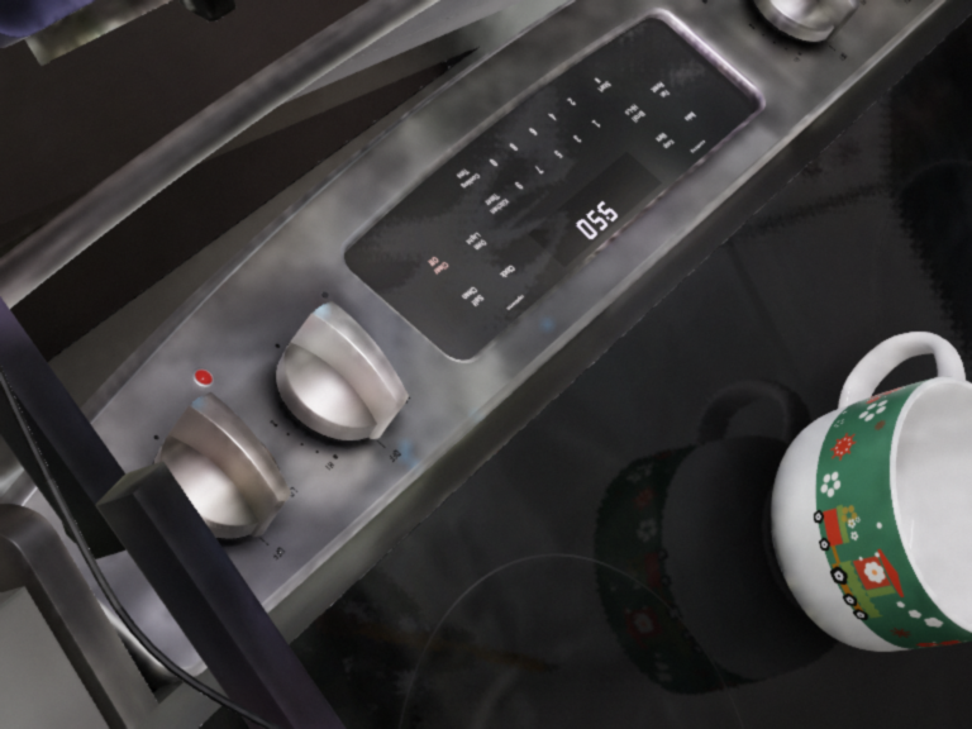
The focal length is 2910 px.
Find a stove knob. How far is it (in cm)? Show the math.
Position in the image: (341, 385)
Edges: (293, 336), (385, 428)
Size in the image = sqrt((385 - 293)^2 + (428 - 336)^2) = 130 px
Actual size: about 5.3 cm
Distance from the camera = focal length * actual size / size in the image = 2910 * 5.3 / 130 = 118.6 cm
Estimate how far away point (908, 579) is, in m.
1.287
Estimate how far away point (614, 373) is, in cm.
130.7
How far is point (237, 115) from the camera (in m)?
1.391
